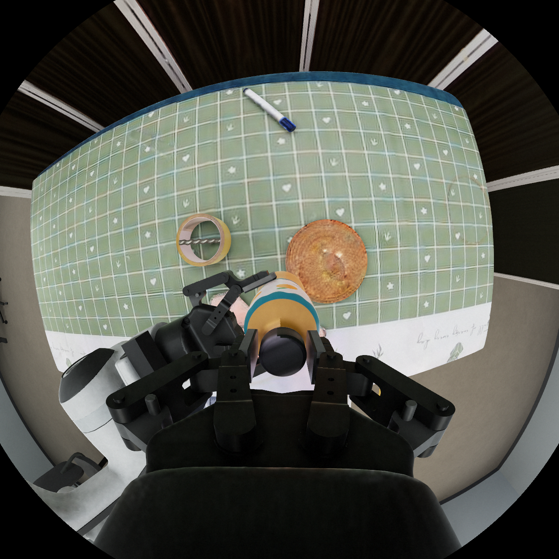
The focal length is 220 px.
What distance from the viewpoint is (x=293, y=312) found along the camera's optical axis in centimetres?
16.1

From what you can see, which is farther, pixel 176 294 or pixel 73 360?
pixel 73 360

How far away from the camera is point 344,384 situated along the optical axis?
2.96 inches

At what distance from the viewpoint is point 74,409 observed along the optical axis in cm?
13.9

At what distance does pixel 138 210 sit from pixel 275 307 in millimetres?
416

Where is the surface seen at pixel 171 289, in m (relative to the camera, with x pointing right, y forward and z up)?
(-0.219, 0.419, -0.021)

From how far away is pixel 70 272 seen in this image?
42.2cm

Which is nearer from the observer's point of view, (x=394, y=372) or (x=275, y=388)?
(x=394, y=372)

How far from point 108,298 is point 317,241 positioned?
1.622 ft

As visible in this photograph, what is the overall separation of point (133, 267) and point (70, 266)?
255 millimetres

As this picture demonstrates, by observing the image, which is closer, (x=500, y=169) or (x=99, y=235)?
(x=99, y=235)

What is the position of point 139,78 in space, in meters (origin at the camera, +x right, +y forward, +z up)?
(-0.531, 0.476, 0.762)

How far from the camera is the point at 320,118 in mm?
362

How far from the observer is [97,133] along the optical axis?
1.205ft

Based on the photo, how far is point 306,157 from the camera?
37.6 centimetres

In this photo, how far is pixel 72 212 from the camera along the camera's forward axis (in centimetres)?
39.9

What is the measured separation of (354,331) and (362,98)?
1.659 feet
